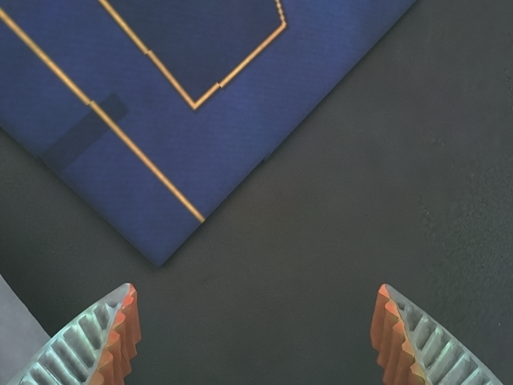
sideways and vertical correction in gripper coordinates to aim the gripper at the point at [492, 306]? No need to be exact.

Right by 0.18 metres, then down by 0.15 metres

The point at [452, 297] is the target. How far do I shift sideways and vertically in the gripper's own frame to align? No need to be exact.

Right by 0.14 metres, then down by 0.13 metres

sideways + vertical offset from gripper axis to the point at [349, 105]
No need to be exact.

Right by 0.05 metres, then up by 0.01 metres

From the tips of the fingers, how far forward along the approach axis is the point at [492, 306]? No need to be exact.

0.18 metres

